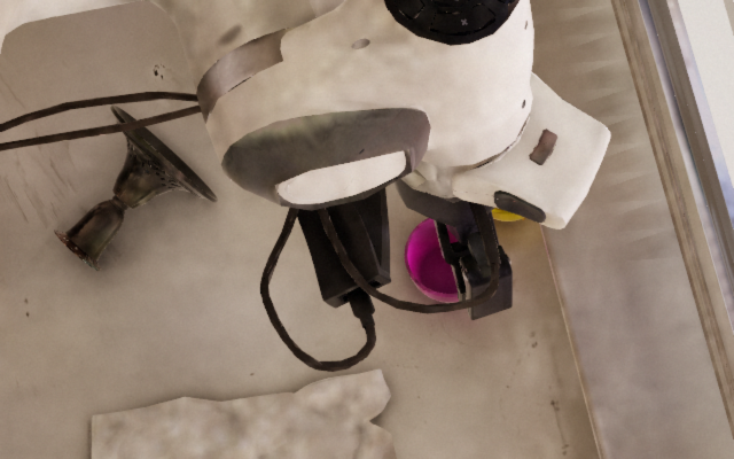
How far would I have to move to get from the dark metal candle holder @ (138, 162) to the surface at (4, 124) in a straight line (centimetres)?
13
Camera-to-dark metal candle holder @ (138, 162) range (centimetres)?
144
Which is the closer of the two, the surface at (248, 101) or the surface at (4, 124)?
surface at (248, 101)
Please compute the straight-line distance between the surface at (10, 70) and the surface at (314, 263). Report lengths in centimetres.
39
Do you think the surface at (586, 264) or the surface at (221, 62) is closer to the camera?
surface at (221, 62)
Length of the straight line joining the surface at (262, 313) and the surface at (248, 101) (centimetres)?
36
